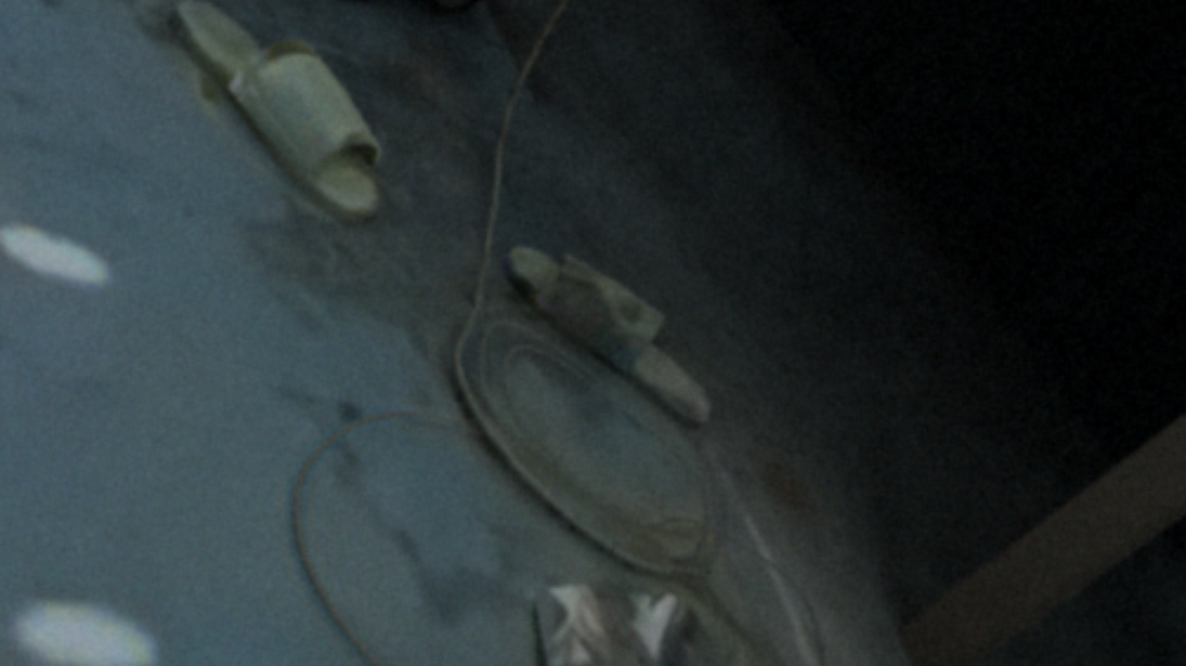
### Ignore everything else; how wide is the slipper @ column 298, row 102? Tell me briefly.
The slipper @ column 298, row 102: about 9cm.

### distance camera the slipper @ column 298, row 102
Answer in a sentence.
The slipper @ column 298, row 102 sits about 106cm away.

